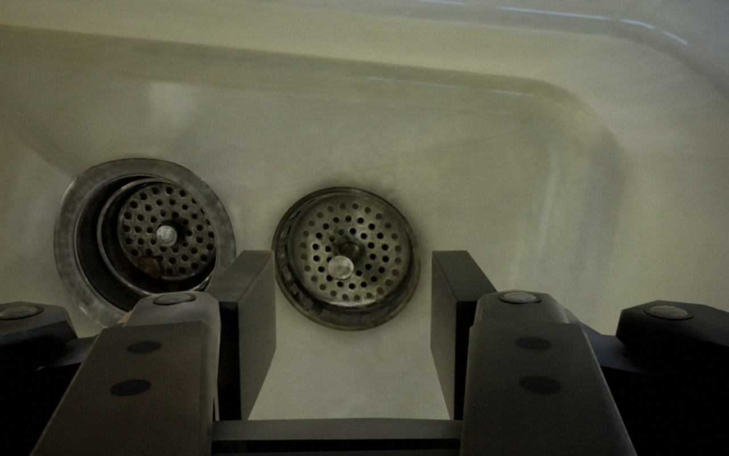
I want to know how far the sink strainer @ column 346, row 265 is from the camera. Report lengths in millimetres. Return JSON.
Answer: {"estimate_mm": 341}
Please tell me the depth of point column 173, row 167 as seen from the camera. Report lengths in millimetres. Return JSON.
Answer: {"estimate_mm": 383}
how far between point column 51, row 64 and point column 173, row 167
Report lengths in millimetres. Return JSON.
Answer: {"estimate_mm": 88}
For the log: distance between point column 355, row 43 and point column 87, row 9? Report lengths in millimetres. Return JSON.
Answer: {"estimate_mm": 108}
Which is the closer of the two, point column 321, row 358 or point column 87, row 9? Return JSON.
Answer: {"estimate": "point column 87, row 9"}
